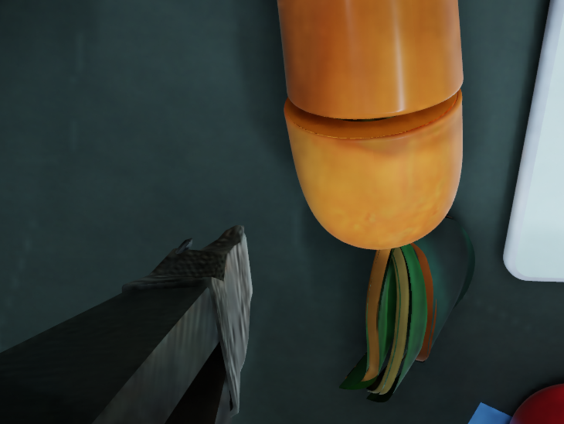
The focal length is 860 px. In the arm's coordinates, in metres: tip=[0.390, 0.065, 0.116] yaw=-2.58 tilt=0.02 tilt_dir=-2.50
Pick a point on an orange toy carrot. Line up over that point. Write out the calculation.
Orange toy carrot: at (382, 187)
Going straight down, the gripper lands at: (410, 143)
Offset right in the picture ≈ -0.006 m
Offset up in the picture ≈ -0.009 m
Picture right, in the arm's axes = (cos(yaw), sin(yaw)) = (cos(-2.58), sin(-2.58)) = (-0.846, -0.533)
Picture up, in the arm's axes = (-sin(yaw), cos(yaw)) = (0.533, -0.846)
Move = offset right * picture right + offset up * picture up = -0.006 * (-0.846, -0.533) + (-0.009) * (0.533, -0.846) = (0.000, 0.011) m
Target = tip + move = (0.390, 0.065) + (0.000, 0.011) = (0.390, 0.076) m
Length of the move = sqrt(0.000^2 + 0.011^2) = 0.011 m
Lined up before the move (within 0.02 m)? 0.011 < 0.02, so yes
